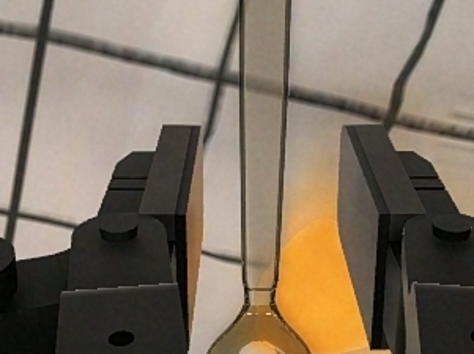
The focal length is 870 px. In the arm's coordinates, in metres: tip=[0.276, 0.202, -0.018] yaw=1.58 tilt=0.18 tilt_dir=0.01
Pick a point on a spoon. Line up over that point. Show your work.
Spoon: at (270, 14)
Where the gripper would land: (265, 85)
Error right in the image ≈ 0.001 m
Error up in the image ≈ 0.016 m
Image right, in the arm's axes = (cos(yaw), sin(yaw)) = (cos(1.58), sin(1.58)) = (-0.009, 1.000)
Image up, in the arm's axes = (-sin(yaw), cos(yaw)) = (-1.000, -0.009)
Move = error right × image right + error up × image up = 0.001 × (-0.009, 1.000) + 0.016 × (-1.000, -0.009) = (-0.016, 0.001) m
Goal = tip + move = (0.276, 0.202) + (-0.016, 0.001) = (0.260, 0.203) m
Distance to move = √((-0.016)² + 0.001²) = 0.016 m
Lined up to begin with (within 0.02 m)? 0.016 < 0.02, so yes
